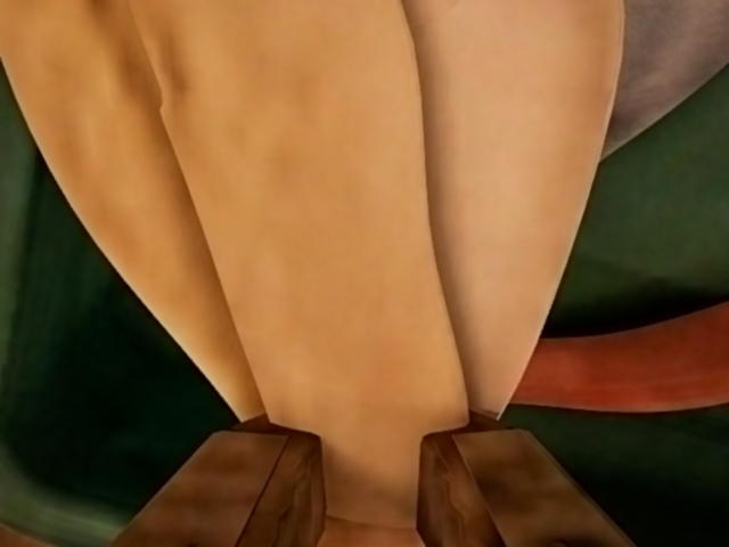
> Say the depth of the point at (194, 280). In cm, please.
12.5
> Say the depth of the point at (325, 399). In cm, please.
11.3
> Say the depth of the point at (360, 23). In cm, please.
9.6
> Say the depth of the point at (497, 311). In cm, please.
11.7
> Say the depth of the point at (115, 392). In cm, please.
21.0
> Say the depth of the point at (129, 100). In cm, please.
11.5
